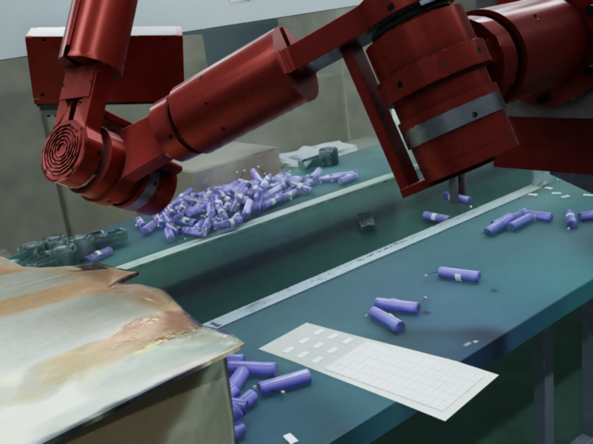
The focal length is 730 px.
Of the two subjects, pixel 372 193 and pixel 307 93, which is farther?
pixel 372 193

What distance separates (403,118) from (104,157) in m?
0.283

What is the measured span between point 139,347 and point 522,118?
451mm

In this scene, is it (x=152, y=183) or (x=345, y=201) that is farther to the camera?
(x=345, y=201)

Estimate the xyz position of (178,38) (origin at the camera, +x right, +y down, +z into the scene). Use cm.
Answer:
(-12.6, -19.7, 77.7)

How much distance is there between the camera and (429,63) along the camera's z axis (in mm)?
512

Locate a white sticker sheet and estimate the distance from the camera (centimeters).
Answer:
[383, 366], 94.6 centimeters

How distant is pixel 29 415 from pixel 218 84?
29.8 centimetres

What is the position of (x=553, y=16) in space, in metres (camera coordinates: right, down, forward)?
(0.214, -0.172, 0.615)

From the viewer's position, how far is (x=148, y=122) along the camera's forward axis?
2.195 ft

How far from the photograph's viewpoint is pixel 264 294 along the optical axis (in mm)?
1299

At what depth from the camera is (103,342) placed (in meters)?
0.652

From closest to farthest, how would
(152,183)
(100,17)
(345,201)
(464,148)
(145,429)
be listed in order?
(464,148) < (145,429) < (100,17) < (152,183) < (345,201)

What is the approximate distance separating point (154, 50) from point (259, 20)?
280 mm

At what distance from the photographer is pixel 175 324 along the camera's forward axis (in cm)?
67.4

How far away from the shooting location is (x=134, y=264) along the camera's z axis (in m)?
1.519

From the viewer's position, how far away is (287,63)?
1.877 ft

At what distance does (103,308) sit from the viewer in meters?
0.728
